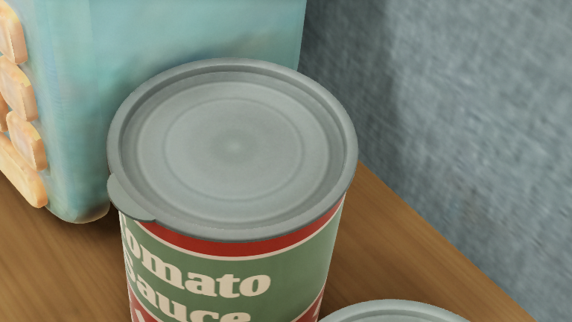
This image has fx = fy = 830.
Q: At what distance from the camera does the tomato sauce can seen at (252, 197) appear (inches)? Leave out the unit.
A: 8.1
Q: The surface at (106, 210) or the surface at (18, 0), farther from camera?
A: surface at (106, 210)
Q: how far away is the surface at (249, 52) from the camera in this shot
Give it in inches. Leave out the unit.
A: 10.5
